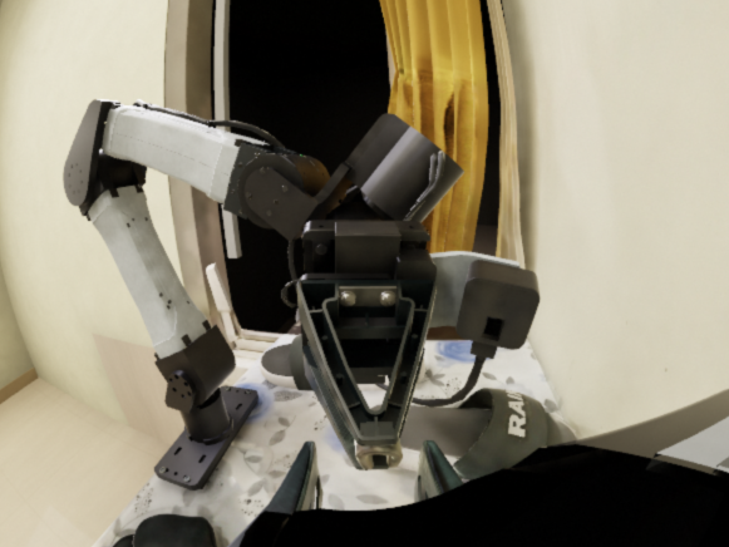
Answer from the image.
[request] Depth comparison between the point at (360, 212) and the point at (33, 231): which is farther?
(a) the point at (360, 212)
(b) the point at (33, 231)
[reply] (b) the point at (33, 231)
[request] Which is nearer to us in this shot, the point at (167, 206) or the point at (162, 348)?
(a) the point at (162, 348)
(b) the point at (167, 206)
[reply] (a) the point at (162, 348)
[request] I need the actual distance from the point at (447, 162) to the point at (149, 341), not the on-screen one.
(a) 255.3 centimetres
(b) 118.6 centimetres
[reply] (b) 118.6 centimetres
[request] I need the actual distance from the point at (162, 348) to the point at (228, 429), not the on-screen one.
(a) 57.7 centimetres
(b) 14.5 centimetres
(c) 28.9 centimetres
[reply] (b) 14.5 centimetres
